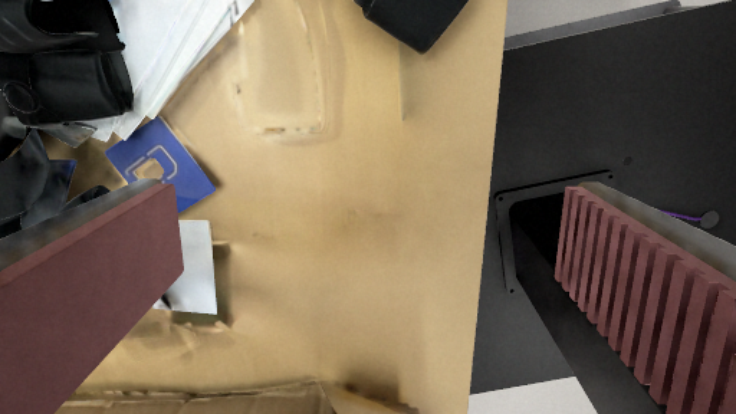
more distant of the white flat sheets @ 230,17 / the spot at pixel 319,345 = the spot at pixel 319,345
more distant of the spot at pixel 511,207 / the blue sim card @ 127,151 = the spot at pixel 511,207
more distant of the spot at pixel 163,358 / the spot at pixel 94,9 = the spot at pixel 163,358
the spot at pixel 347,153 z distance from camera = 27 centimetres
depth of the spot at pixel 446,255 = 30 centimetres
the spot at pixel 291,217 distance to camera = 29 centimetres
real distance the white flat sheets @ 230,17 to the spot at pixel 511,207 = 56 centimetres
